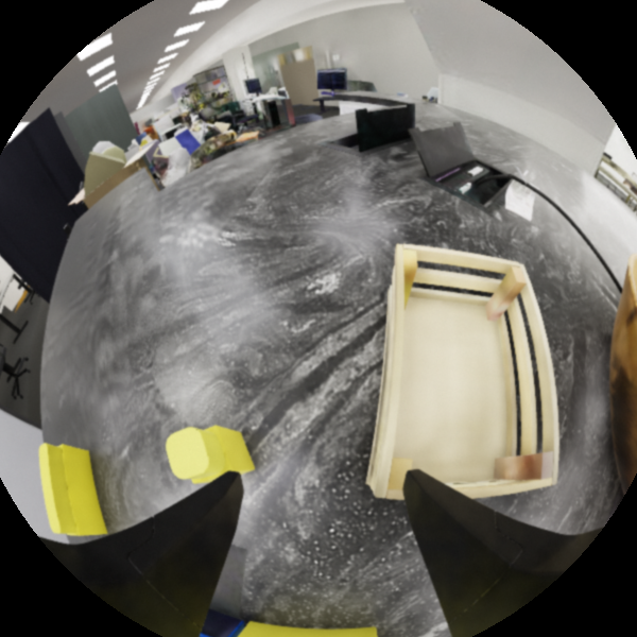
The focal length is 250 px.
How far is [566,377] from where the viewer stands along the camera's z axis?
0.14 meters

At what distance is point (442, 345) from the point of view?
0.589ft

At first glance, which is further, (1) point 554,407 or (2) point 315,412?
(2) point 315,412

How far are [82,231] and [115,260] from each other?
44.5 centimetres

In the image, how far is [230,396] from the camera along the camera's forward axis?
0.18 metres

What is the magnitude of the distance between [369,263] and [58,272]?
769mm

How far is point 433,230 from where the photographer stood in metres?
0.26

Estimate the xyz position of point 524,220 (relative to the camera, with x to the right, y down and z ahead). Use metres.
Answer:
(0.313, -0.148, 0.257)

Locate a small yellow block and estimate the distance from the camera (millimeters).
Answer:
[222,449], 126 millimeters

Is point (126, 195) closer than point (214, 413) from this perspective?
No

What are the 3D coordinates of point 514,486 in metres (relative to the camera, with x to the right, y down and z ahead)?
(0.099, 0.085, 0.075)

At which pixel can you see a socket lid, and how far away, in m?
(437, 148), 0.319 m

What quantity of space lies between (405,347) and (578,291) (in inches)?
10.57

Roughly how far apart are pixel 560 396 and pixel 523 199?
32.3 centimetres

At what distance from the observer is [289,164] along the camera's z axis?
397 millimetres

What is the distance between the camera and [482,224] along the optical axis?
0.26 meters

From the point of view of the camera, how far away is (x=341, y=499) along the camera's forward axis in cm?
13.4

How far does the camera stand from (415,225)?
263mm

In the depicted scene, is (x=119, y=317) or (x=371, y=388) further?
(x=119, y=317)
